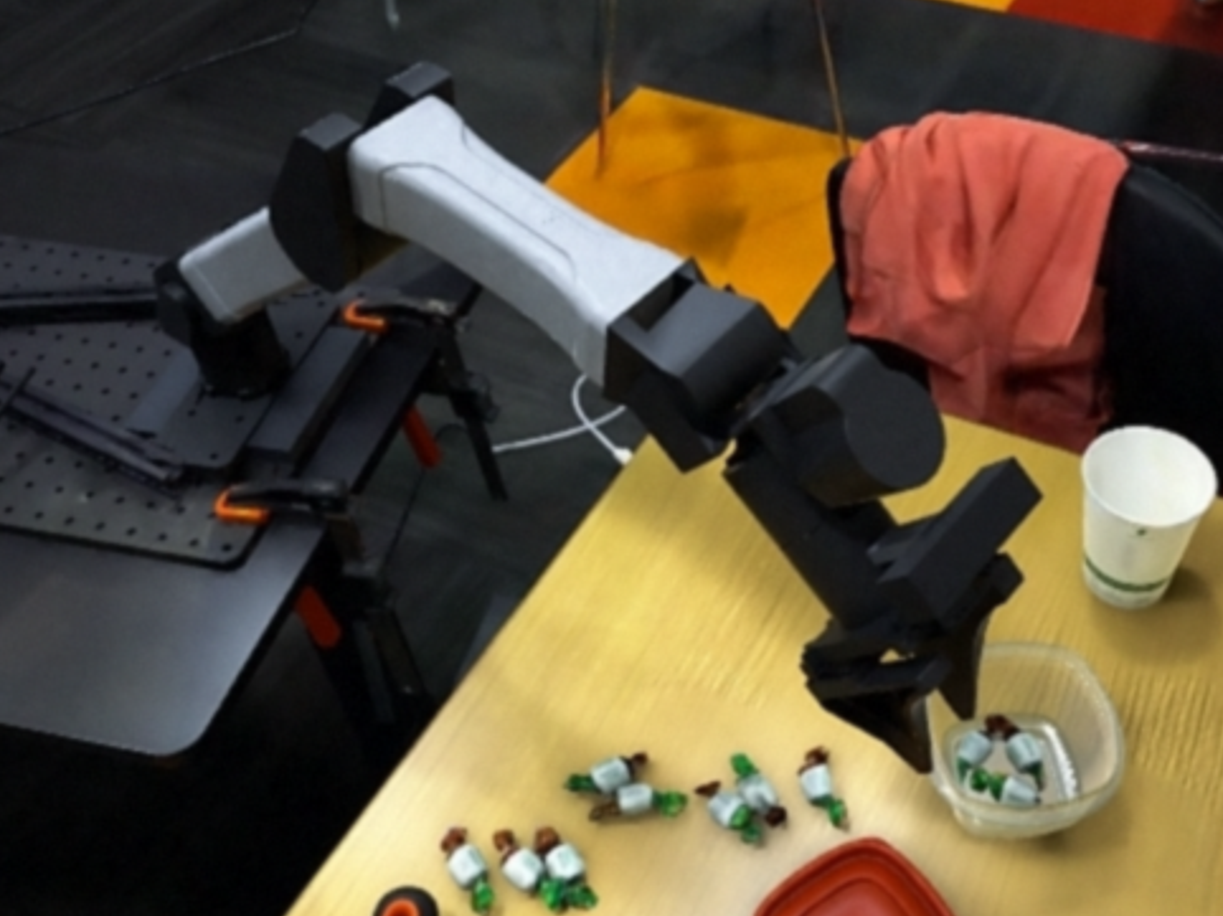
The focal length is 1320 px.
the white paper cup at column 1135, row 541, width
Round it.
8 centimetres
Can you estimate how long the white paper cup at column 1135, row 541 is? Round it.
13 centimetres
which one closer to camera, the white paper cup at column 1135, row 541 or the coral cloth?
The white paper cup
